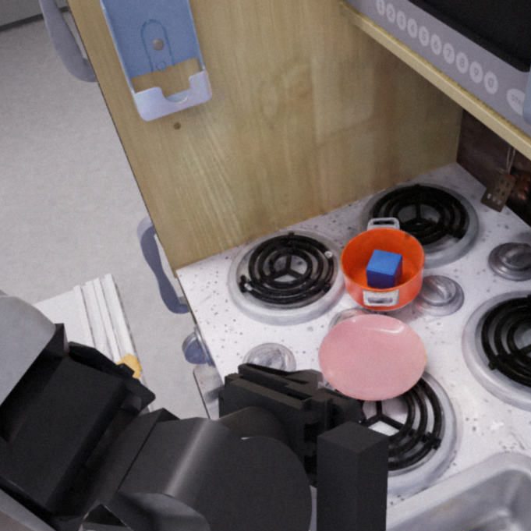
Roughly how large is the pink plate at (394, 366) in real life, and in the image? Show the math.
Physical span ~ 9.8 cm
Edges: (318, 357), (426, 357)
Span in the image = 426 - 318 = 108 px
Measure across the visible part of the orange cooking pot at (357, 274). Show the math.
Physical span ~ 9.0 cm
Edges: (352, 298), (414, 237)
Span in the image = sqrt((414 - 352)**2 + (298 - 237)**2) = 87 px
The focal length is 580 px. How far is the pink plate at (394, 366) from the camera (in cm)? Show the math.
Depth = focal length * physical span / span in the image = 580 * 9.8 / 108 = 52.6 cm
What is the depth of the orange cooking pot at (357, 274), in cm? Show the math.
Depth = focal length * physical span / span in the image = 580 * 9.0 / 87 = 60.0 cm
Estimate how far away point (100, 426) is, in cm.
27.9
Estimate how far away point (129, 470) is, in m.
0.254
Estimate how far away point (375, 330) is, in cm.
55.8
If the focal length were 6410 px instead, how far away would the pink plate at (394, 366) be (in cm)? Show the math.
Depth = focal length * physical span / span in the image = 6410 * 9.8 / 108 = 581.6 cm
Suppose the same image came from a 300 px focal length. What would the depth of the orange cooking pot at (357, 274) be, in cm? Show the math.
Depth = focal length * physical span / span in the image = 300 * 9.0 / 87 = 31.0 cm
